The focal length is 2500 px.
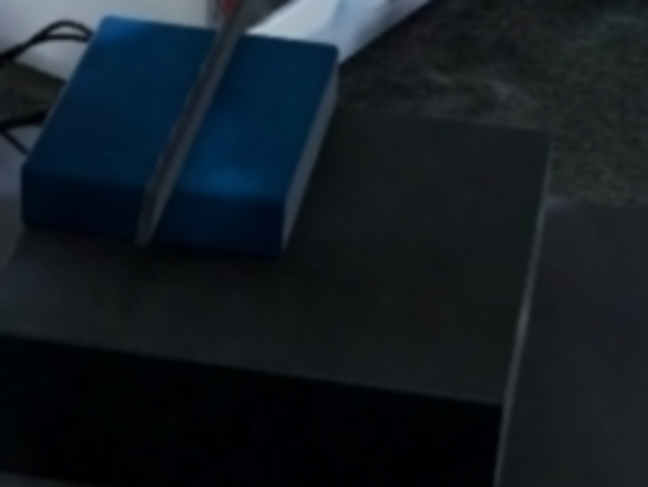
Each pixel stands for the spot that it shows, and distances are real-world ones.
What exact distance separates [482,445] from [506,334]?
0.272ft

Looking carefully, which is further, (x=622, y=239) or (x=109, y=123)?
(x=622, y=239)

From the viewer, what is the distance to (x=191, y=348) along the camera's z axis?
60.95 inches

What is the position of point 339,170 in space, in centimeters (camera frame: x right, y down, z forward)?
(1.1, -5.1, 174.8)

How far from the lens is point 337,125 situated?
180.3 cm

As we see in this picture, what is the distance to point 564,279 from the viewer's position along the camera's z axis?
1.854m

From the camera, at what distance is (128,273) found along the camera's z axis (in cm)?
161.7

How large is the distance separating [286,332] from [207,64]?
0.233 meters

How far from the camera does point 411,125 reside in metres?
1.810

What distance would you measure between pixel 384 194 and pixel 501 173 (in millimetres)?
91

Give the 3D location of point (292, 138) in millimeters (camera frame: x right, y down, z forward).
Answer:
(-21, -70, 1679)

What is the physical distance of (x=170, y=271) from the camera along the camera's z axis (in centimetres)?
162.3

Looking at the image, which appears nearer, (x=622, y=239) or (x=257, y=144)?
(x=257, y=144)

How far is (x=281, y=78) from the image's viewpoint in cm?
175.3

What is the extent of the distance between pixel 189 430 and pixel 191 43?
13.49 inches

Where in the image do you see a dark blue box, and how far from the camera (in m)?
(186, 138), 1.639 m

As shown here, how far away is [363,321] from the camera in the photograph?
1.585 m
